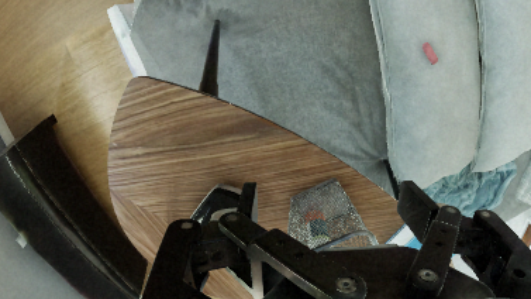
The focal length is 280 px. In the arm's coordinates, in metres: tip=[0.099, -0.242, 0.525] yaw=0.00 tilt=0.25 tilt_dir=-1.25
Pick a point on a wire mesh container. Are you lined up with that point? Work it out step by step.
Wire mesh container: at (326, 185)
Spot straight below the gripper: (269, 39)
Error right in the image ~ 0.039 m
Error up in the image ~ -0.103 m
Image right, in the arm's axes = (cos(yaw), sin(yaw)) = (cos(0.00), sin(0.00)) = (1.000, 0.000)
Image up, in the arm's axes = (-sin(yaw), cos(yaw)) = (0.000, 1.000)
Move = error right * image right + error up * image up = 0.039 * (1.000, 0.000) + (-0.103) * (0.000, 1.000) = (0.039, -0.103) m
Goal = tip + move = (0.099, -0.242) + (0.039, -0.103) = (0.138, -0.345) m
Distance to move = sqrt(0.039**2 + (-0.103)**2) = 0.110 m
Lined up (within 0.02 m)? 0.110 >= 0.02, so no
